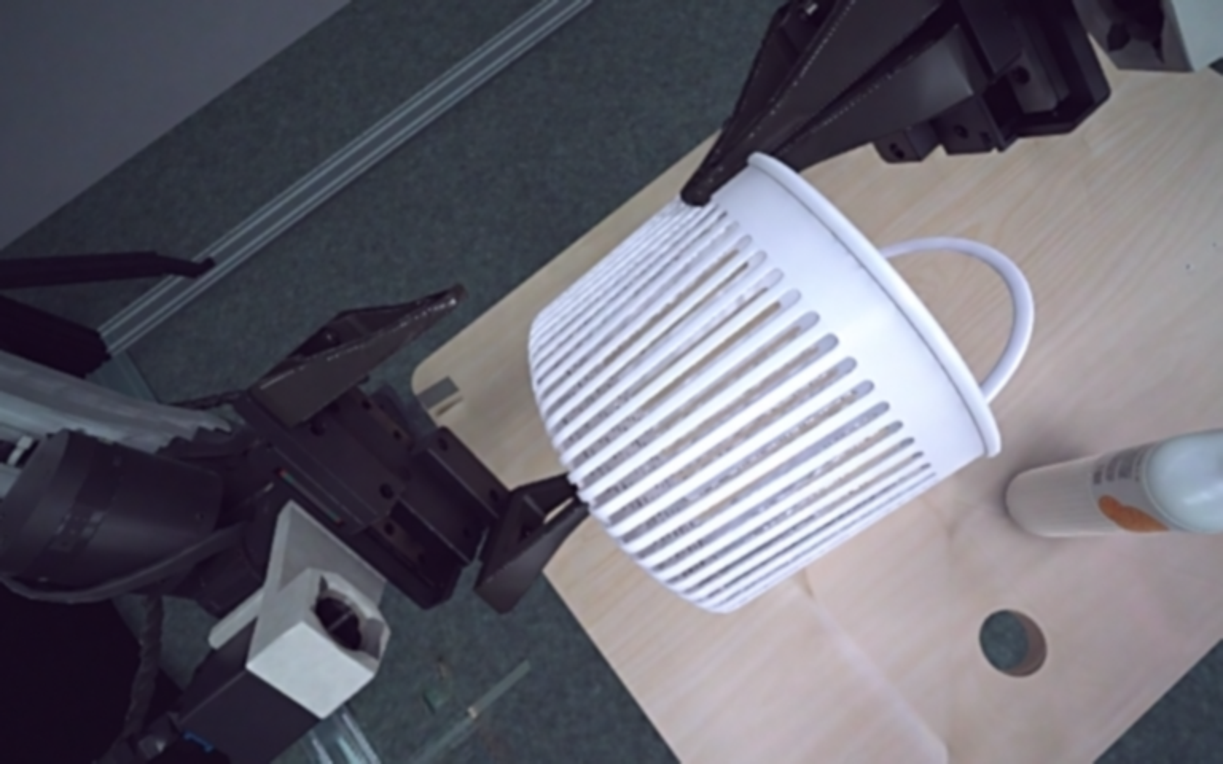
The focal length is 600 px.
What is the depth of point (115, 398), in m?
0.374
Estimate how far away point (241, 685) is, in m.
0.165
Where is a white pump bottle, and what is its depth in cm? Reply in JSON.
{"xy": [1190, 483], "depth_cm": 33.0}
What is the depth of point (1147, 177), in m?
0.561
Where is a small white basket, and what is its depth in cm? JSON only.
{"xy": [591, 436], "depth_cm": 15.6}
